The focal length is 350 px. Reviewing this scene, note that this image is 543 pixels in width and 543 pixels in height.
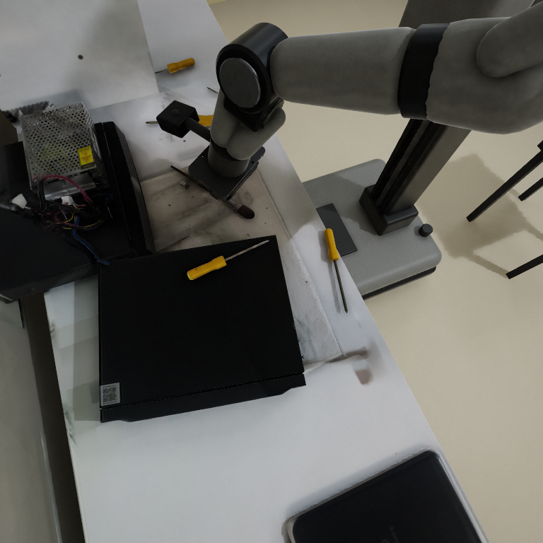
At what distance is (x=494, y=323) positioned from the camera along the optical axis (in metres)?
1.299

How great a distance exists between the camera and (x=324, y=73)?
283 mm

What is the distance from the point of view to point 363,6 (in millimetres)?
1929

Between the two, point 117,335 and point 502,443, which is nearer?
point 117,335

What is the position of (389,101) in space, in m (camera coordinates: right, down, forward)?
(0.092, -0.133, 0.270)

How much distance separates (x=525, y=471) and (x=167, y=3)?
1.672 metres

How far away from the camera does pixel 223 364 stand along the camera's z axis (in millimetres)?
449

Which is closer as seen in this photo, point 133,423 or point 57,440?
point 133,423

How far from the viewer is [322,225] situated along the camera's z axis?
585 mm

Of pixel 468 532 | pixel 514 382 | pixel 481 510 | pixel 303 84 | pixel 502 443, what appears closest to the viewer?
pixel 303 84

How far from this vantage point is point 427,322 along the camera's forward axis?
1.291 metres

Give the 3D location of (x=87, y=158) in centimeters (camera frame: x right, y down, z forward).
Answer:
(-27.2, -16.6, 51.0)

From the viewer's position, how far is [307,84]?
0.972ft

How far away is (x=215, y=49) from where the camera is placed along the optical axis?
0.725 meters

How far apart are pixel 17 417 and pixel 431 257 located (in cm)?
116.5

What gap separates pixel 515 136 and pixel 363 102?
5.887ft

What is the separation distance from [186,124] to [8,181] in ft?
1.017
